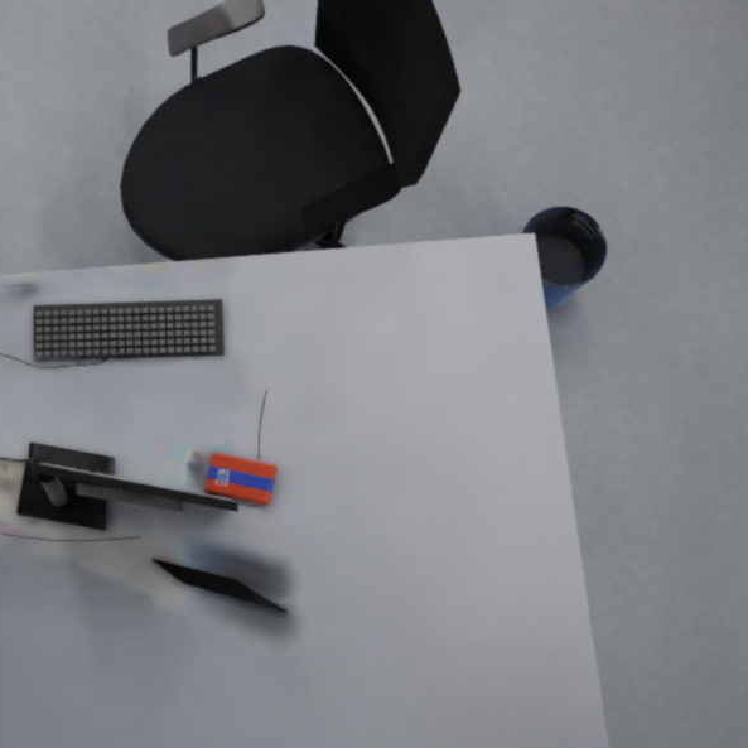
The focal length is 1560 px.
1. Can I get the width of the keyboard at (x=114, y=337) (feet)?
About 0.4 feet
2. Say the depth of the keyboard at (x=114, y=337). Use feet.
About 11.8 feet
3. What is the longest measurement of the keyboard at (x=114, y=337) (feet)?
About 1.4 feet
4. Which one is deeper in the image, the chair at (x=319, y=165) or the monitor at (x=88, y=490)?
The chair
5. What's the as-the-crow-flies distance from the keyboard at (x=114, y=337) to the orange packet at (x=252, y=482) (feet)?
About 1.5 feet
